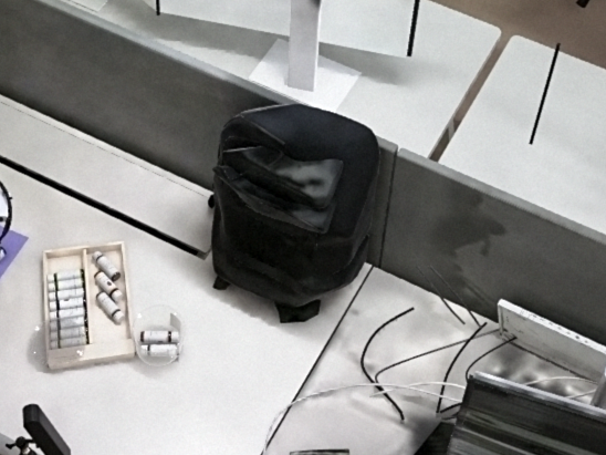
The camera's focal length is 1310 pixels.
Prompt: Is the spot at (553, 406) nearer to the point the photo was taken from than the spot at (27, 133)?
Response: Yes

Prompt: Tell me the distance between the camera and the black backpack located at (275, 193). Answer in a sentence.
Response: The distance between the lens and the black backpack located at (275, 193) is 2.63 metres.

Prompt: Who's farther from the camera here, the spot at (478, 41) or the spot at (59, 376)? Answer in a sentence.
Response: Comparing how far the spot at (478, 41) and the spot at (59, 376) are from the camera, the farther is the spot at (478, 41).

Prompt: What's the spatial distance between the black backpack located at (275, 193) and the spot at (134, 86)? Answer in a sentence.
Response: distance from the black backpack located at (275, 193) to the spot at (134, 86) is roughly 0.50 metres

Prompt: camera to the spot at (583, 136) distance pls
Answer in a sentence.
Response: In this image, the depth of the spot at (583, 136) is roughly 3.19 metres.

Prompt: Estimate the camera's range to the spot at (134, 86). Answer in a sentence.
Response: Along the camera's viewing axis, the spot at (134, 86) is 2.92 metres out.

